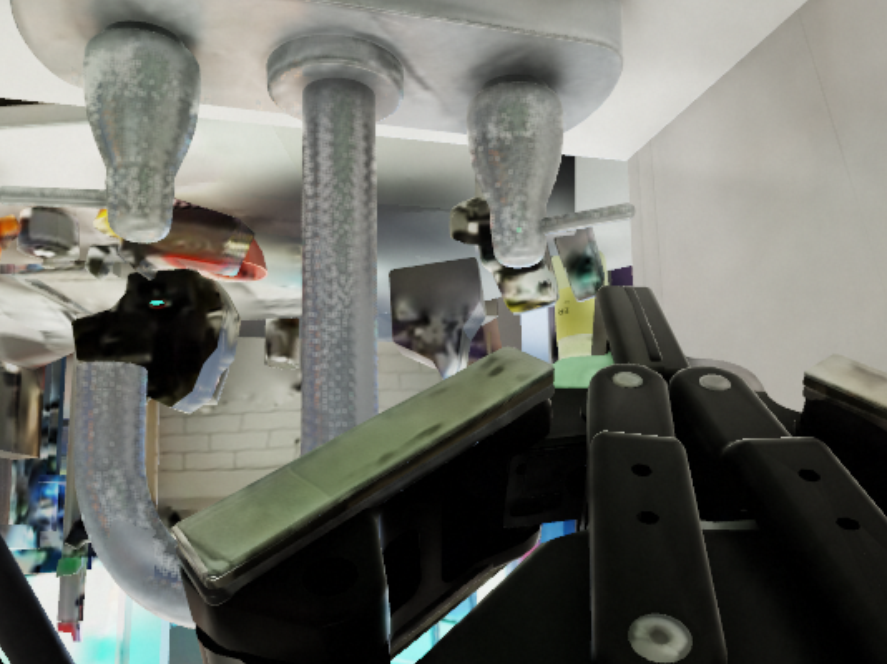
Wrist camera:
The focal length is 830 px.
Query: Robot, how far are your fingertips from the tap knob @ 137,138 (mm)? Tell me briefly.
Result: Distance from the fingertips to the tap knob @ 137,138: 122 millimeters.
Query: State the lateral offset of the tap spout @ 328,319 with respect to the gripper tips. Answer in mm. Answer in a sentence.
Result: Measured sideways from the fingers, the position of the tap spout @ 328,319 is 66 millimeters left.
Query: Quick one: fingertip distance to the spot at 341,326 (mm)? Answer in a sentence.
Result: The straight-line distance between the gripper tips and the spot at 341,326 is 72 millimeters.
